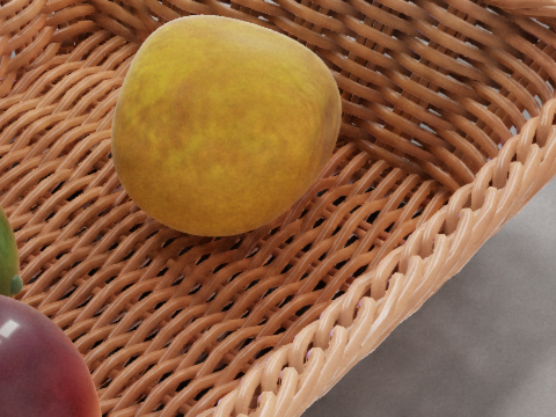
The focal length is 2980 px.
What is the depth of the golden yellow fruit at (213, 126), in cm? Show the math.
Actual size ≈ 5.6 cm
Opposite edges: (119, 95), (326, 164)
Apparent size = √((326 − 119)² + (164 − 95)²) = 218 px
Depth = focal length × actual size / apparent size = 2980 × 5.6 / 218 = 76.6 cm
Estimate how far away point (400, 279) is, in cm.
68.6
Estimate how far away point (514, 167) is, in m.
0.72
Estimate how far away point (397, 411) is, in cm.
74.5
